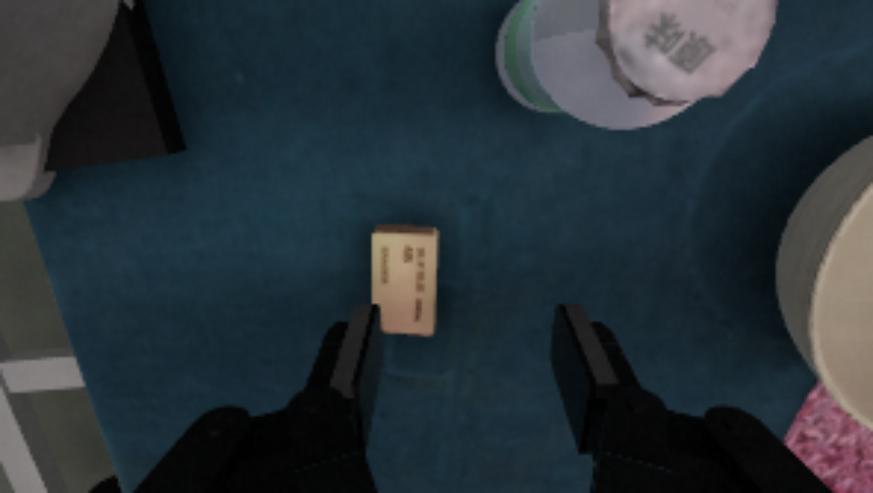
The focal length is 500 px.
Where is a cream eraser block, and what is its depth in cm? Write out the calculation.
Location: (390, 270)
Endpoints: (404, 225), (404, 332)
Size in pixels = 332 − 225 = 107 px
Actual size ≈ 4.4 cm
Depth = focal length × actual size ÷ size in pixels = 500 × 4.4 ÷ 107 = 20.6 cm
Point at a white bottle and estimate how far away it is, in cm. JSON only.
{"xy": [679, 16], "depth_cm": 7.7}
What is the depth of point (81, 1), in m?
0.153
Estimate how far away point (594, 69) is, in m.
0.090
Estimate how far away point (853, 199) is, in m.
0.143
